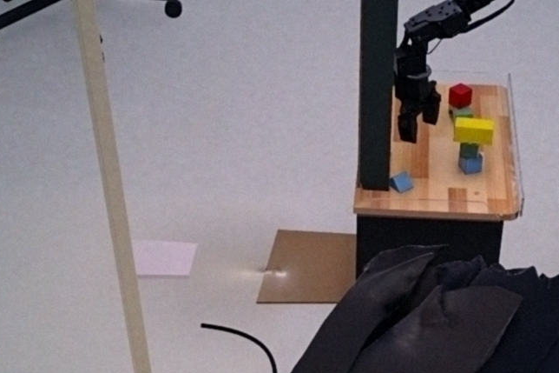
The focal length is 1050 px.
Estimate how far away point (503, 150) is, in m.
1.740
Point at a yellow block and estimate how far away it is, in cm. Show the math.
Position in the image: (483, 127)
Endpoints: (454, 129), (493, 132)
Span in pixels = sqrt((493 - 454)^2 + (132 - 129)^2) = 39 px
Physical span: about 6.1 cm
Distance from the camera = focal length * physical span / span in pixels = 1050 * 6.1 / 39 = 164.2 cm
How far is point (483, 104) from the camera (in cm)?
185.8
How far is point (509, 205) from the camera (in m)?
1.619
